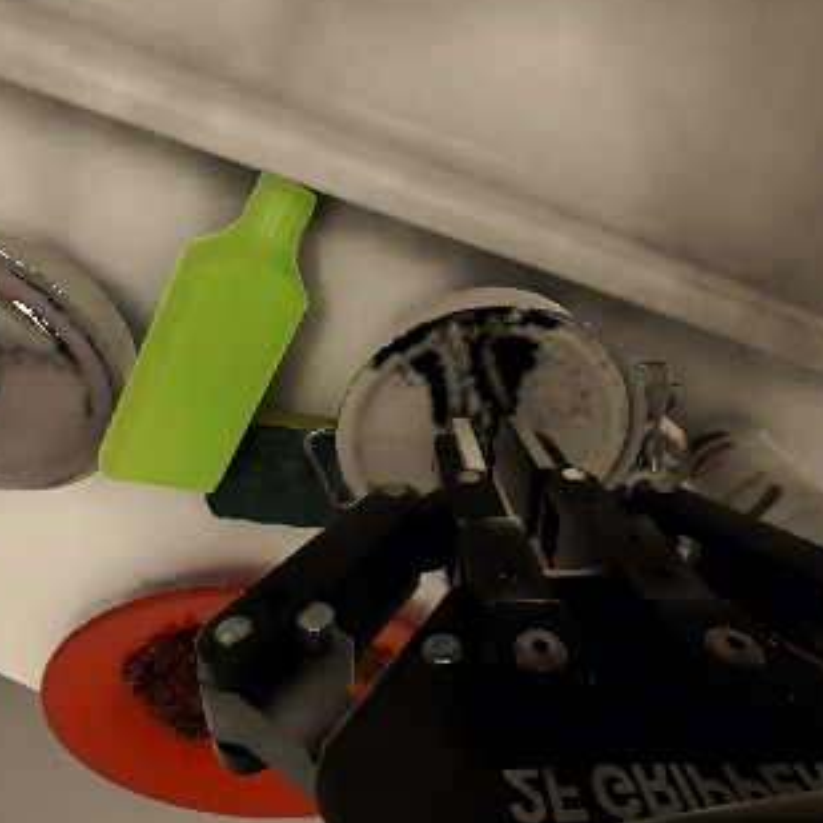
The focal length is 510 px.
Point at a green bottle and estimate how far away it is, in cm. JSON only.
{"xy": [251, 326], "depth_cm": 16.7}
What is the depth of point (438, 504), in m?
0.122
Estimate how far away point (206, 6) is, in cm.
13.9
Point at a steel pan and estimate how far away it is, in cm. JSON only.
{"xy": [22, 257], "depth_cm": 16.2}
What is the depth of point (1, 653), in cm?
30.4
